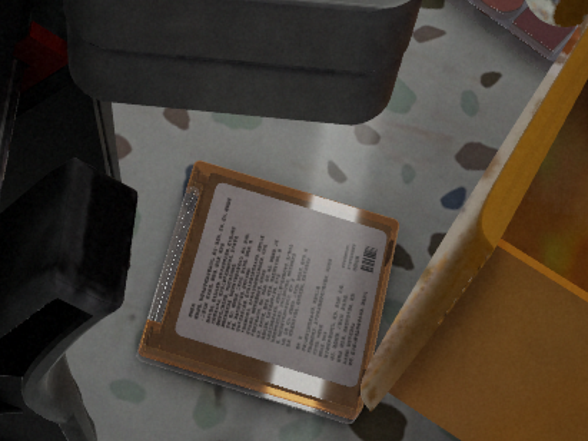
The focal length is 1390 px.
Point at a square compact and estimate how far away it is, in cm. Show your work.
Pixel: (281, 267)
Edge pixels: (164, 259), (379, 323)
Size in the image = sqrt((379 - 164)^2 + (323 - 259)^2) = 224 px
Actual size: about 7.0 cm
Depth = focal length * actual size / size in the image = 1390 * 7.0 / 224 = 43.4 cm
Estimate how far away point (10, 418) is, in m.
0.27
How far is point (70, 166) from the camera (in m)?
0.19
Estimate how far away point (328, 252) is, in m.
0.45
